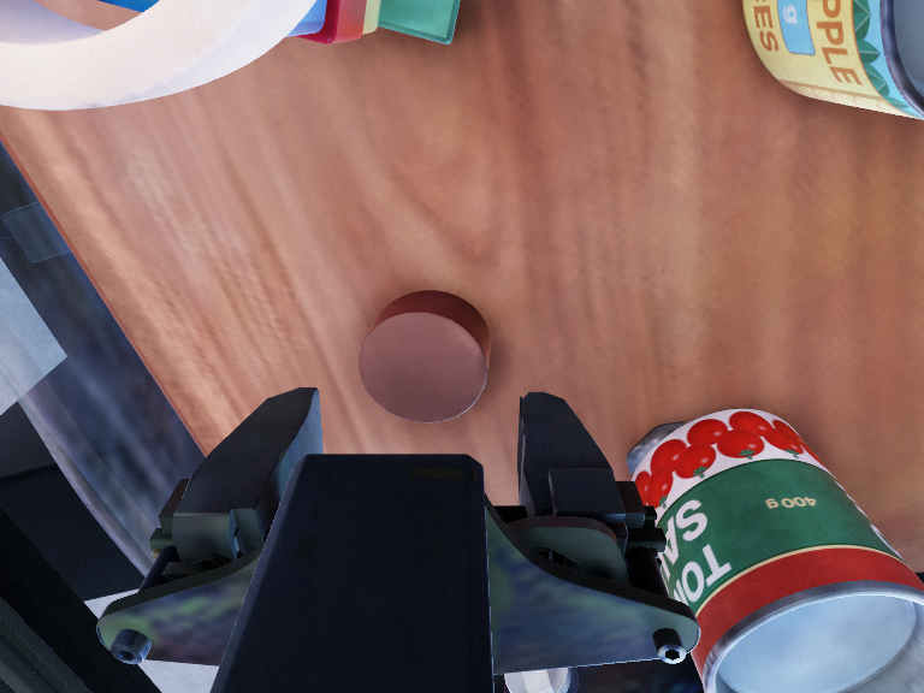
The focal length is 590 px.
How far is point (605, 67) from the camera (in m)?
0.161
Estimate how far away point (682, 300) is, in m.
0.195
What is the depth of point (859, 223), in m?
0.183
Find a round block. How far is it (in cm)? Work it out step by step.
Pixel: (420, 379)
Edges: (398, 416), (458, 296)
Apparent size = √((458 - 398)² + (416 - 296)²) = 134 px
Real size ≈ 4.5 cm
Distance = focal length × real size / apparent size = 590 × 4.5 / 134 = 19.8 cm
